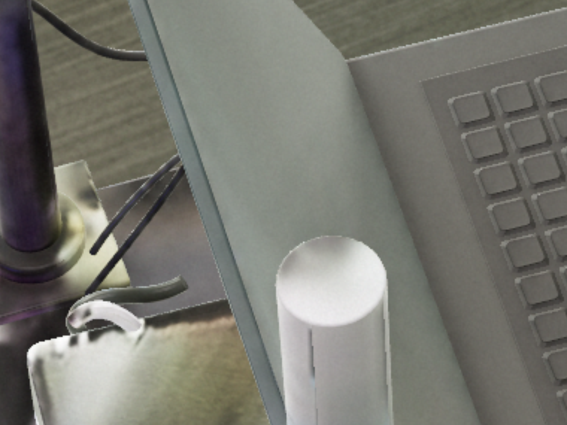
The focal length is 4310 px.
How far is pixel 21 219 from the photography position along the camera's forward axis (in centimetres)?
189.9

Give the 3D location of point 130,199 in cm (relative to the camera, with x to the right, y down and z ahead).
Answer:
(-6.6, -0.6, 187.3)

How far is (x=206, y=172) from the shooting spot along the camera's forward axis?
59.34 inches

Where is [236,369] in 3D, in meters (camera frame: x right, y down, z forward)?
(-0.020, 0.067, 1.842)

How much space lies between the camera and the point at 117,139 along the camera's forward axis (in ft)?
9.600

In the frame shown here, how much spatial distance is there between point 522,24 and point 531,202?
0.303 ft

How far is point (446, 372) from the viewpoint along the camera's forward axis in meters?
1.707

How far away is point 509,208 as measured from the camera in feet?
5.838

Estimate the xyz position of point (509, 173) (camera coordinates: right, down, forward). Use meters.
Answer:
(0.094, -0.016, 1.789)

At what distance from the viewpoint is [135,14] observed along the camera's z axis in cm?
154.9

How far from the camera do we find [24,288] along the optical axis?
75.62 inches

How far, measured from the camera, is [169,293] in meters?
1.862

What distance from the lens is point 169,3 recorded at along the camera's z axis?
1580 millimetres
